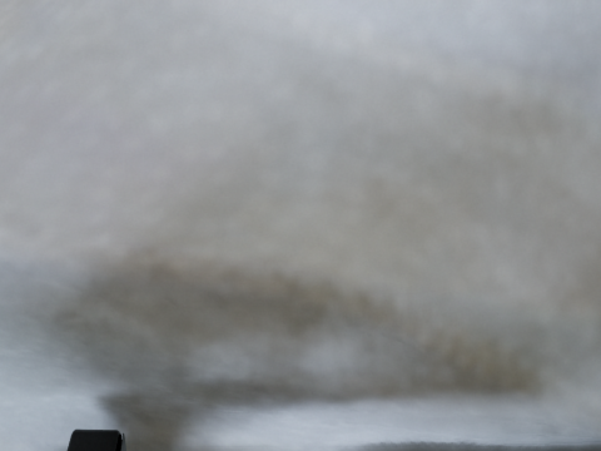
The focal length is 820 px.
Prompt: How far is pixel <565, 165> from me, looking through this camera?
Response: 11.4 centimetres

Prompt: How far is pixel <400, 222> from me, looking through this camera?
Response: 10.9 centimetres

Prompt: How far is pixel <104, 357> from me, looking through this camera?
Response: 11.3 centimetres

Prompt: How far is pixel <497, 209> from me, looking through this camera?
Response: 11.2 centimetres

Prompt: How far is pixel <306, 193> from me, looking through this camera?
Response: 10.6 centimetres

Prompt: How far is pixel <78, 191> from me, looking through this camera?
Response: 9.9 centimetres

